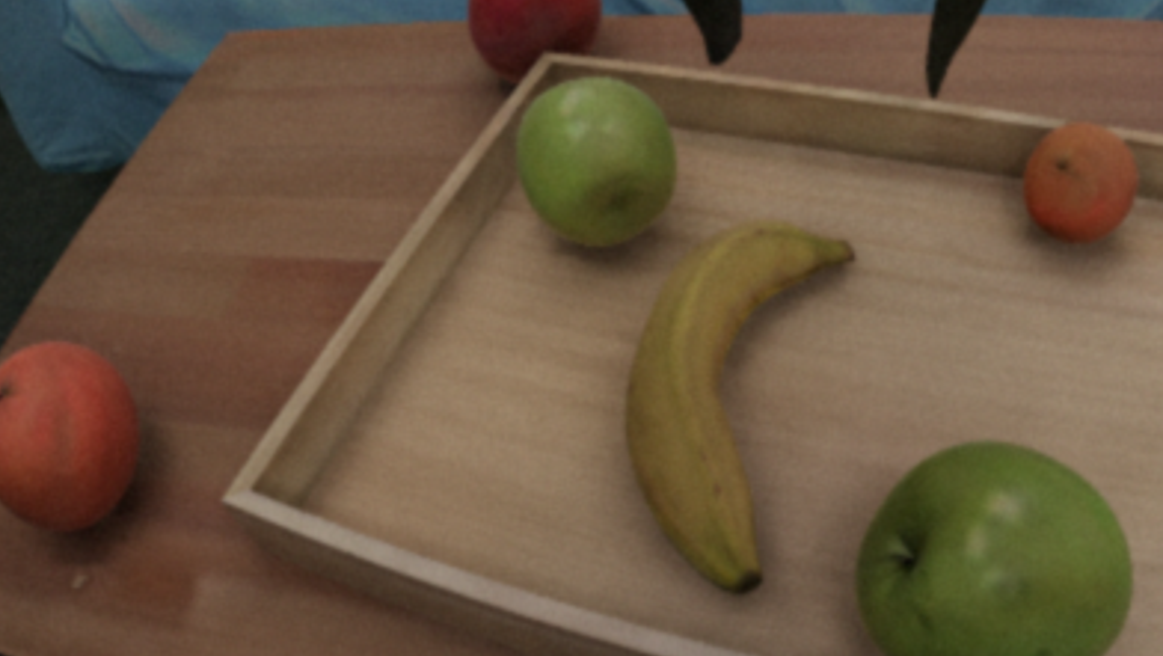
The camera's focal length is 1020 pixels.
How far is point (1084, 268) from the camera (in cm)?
42.8
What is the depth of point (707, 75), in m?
0.502
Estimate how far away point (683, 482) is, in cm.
32.8
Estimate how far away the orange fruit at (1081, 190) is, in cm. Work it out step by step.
Real span ≈ 5.3 cm
Edges: (1081, 122), (1081, 242)
Span in the image = 242 − 122 = 120 px
Depth = focal length × real span / span in the image = 1020 × 5.3 / 120 = 45.0 cm
